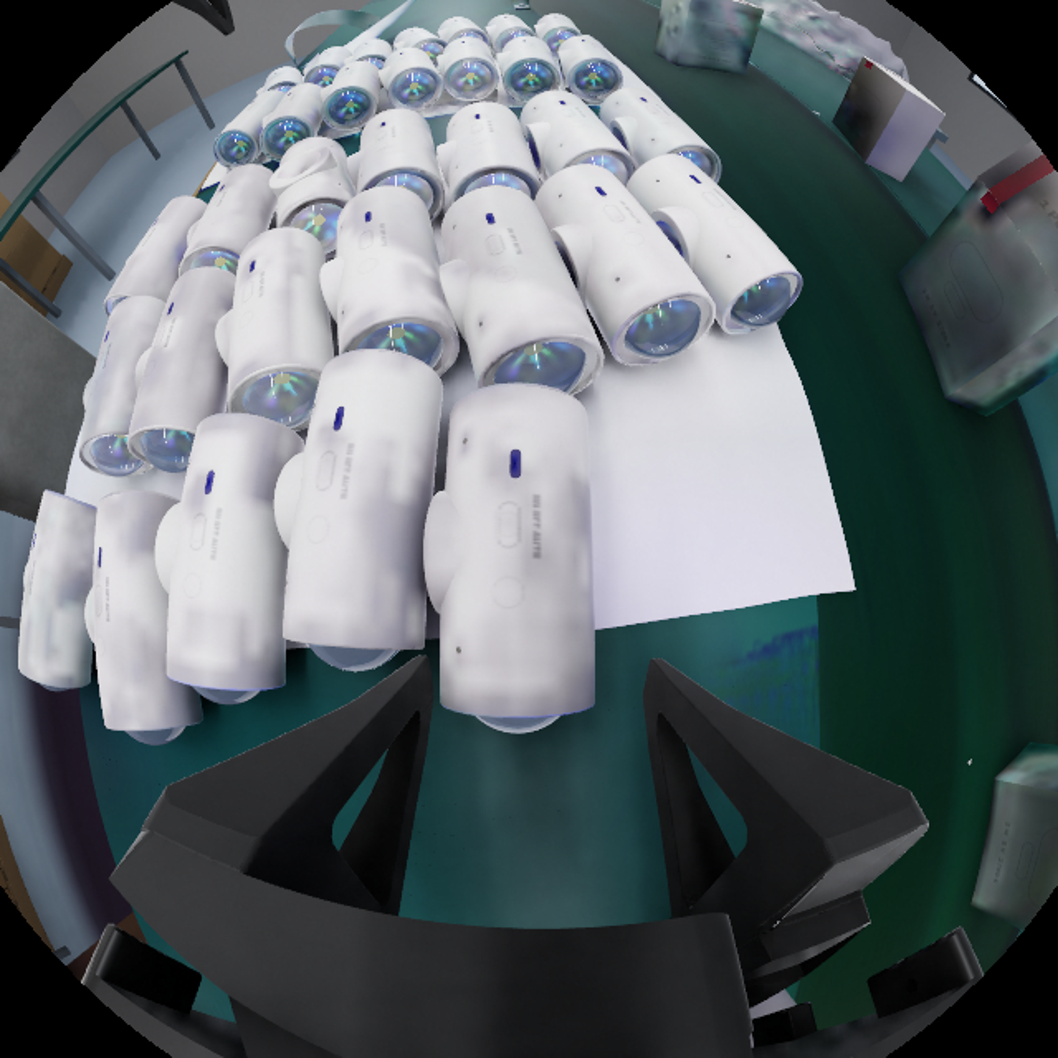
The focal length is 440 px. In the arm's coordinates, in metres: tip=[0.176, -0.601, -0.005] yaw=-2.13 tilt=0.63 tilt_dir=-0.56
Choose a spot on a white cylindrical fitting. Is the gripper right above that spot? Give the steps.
White cylindrical fitting: pixel (524, 65)
Where the gripper would land: (538, 671)
Offset right in the image ≈ -0.014 m
Offset up in the image ≈ 0.422 m
Image right, in the arm's axes = (cos(yaw), sin(yaw)) = (cos(-2.13), sin(-2.13)) = (-0.531, -0.848)
Image up, in the arm's axes = (-sin(yaw), cos(yaw)) = (0.848, -0.531)
Move = offset right × image right + offset up × image up = -0.014 × (-0.531, -0.848) + 0.422 × (0.848, -0.531) = (0.365, -0.212) m
New position = tip + move = (0.176, -0.601) + (0.365, -0.212) = (0.541, -0.813) m
Length of the move = √(0.365² + (-0.212)²) = 0.422 m
Lined up (within 0.02 m)? 0.422 ≥ 0.02, so no
